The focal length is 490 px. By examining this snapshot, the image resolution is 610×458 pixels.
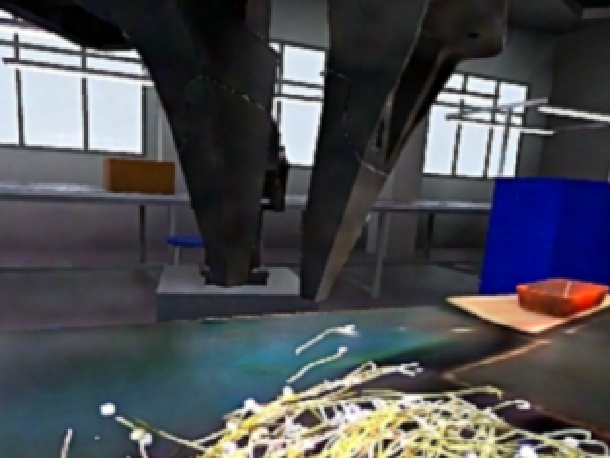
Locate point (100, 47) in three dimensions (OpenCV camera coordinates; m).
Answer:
(-0.074, -0.062, 0.181)

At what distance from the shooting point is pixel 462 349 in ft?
0.98

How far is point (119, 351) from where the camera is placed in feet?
0.83

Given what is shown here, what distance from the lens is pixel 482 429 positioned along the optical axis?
18.9cm

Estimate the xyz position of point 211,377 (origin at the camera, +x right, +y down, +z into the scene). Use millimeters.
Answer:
(-46, 73, 227)

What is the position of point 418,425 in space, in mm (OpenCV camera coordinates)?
(45, 81, 193)

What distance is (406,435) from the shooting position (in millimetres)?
171

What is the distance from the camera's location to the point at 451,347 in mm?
300

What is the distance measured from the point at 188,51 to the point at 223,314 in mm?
323

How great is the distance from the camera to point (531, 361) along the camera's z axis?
28.5cm

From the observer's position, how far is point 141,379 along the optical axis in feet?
0.72

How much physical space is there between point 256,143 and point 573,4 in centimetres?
8.4

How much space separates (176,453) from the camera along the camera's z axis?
0.15 meters

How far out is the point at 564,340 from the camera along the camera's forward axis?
0.34 metres
